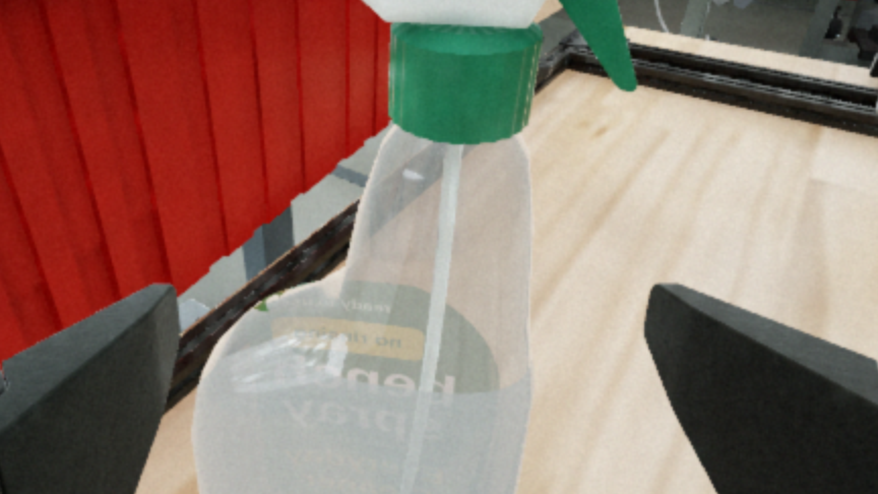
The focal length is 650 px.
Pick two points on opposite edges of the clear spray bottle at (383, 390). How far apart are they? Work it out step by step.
True span ≈ 9.2 cm
Opposite edges: (205, 365), (529, 411)
Span in pixels = √((529 − 205)² + (411 − 365)²) = 327 px
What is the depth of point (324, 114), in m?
0.434
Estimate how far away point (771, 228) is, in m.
0.474
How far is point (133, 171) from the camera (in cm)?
30.4
